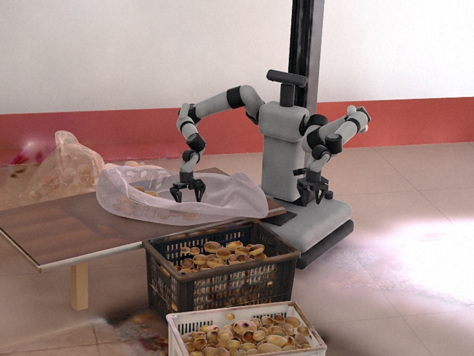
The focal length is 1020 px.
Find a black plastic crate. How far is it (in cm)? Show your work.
Pixel: (249, 227)
Endpoints: (147, 284), (300, 256)
Apparent size = √((300 − 147)² + (284 − 256)²) = 156 px
Physical size ≈ 60.1 cm
Distance = focal length × physical size / apparent size = 1020 × 60.1 / 156 = 393.0 cm
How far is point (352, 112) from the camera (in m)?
3.893
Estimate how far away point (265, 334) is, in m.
3.403
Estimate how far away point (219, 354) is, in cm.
331.9
